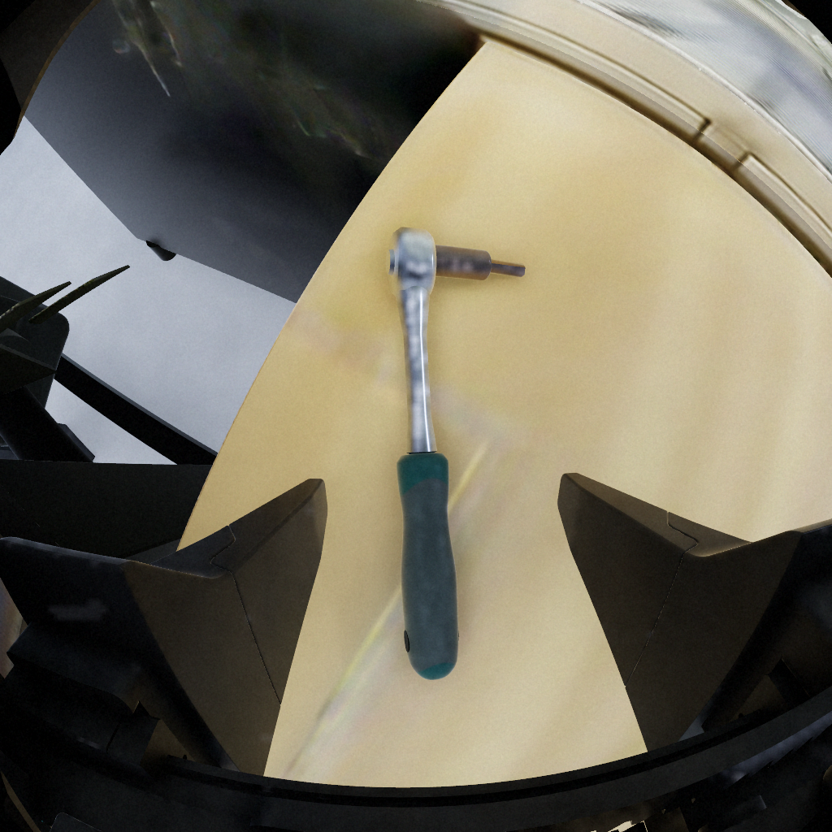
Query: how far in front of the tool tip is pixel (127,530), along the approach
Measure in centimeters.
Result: roughly 10.7 cm
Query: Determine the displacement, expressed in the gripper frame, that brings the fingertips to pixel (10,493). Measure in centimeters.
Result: left 24.4 cm; down 4.2 cm; forward 4.9 cm
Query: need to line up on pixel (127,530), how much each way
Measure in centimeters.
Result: left 20.5 cm; down 9.7 cm
